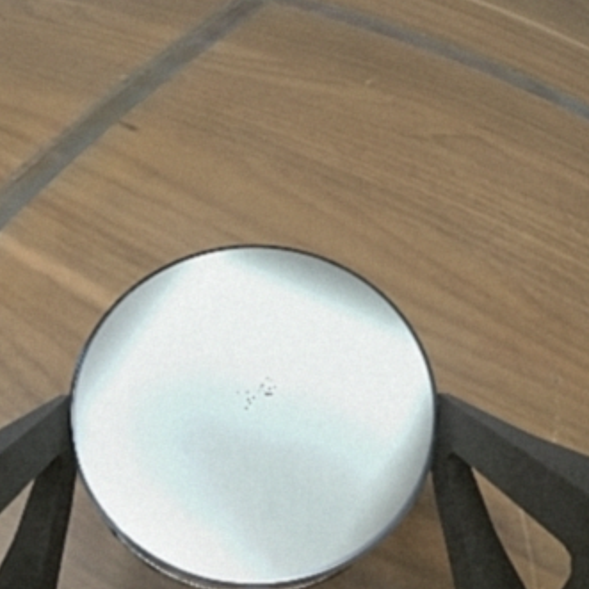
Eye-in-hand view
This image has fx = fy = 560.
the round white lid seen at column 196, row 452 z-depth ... 11.0cm
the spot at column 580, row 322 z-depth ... 20.8cm
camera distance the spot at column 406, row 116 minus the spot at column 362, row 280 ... 13.0cm
